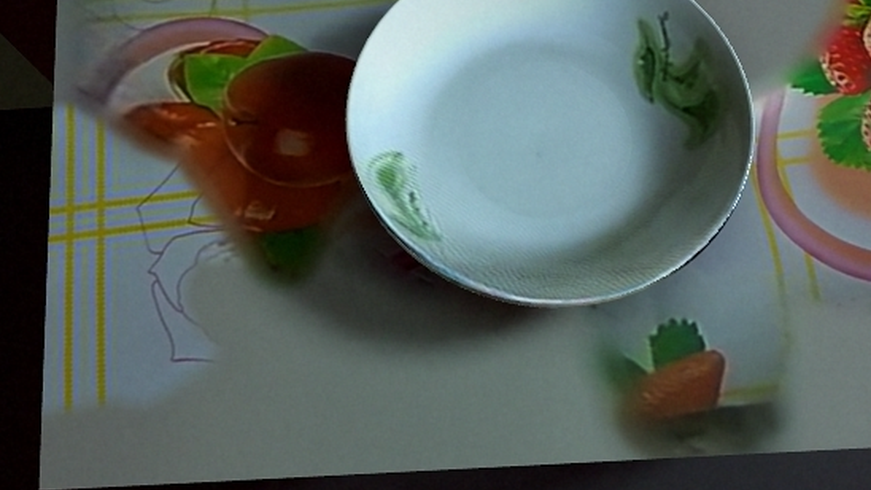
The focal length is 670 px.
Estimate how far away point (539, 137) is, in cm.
29.2
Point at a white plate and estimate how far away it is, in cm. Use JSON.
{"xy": [587, 59], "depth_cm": 30.0}
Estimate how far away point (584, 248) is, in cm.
27.0
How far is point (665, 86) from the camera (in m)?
0.290
